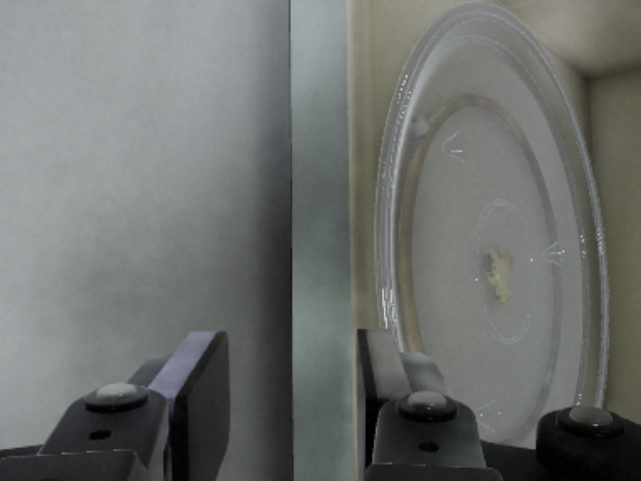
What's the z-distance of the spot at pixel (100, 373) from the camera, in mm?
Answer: The depth is 230 mm.
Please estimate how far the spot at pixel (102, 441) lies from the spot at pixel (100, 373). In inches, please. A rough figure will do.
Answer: Close to 6 in.
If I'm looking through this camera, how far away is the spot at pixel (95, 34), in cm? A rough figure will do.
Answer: Depth: 24 cm.
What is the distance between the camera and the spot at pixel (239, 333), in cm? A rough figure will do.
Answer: I'd say 28 cm.
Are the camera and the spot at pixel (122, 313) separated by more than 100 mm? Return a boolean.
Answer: true
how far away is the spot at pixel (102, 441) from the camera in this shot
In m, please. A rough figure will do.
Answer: 0.08 m or so.
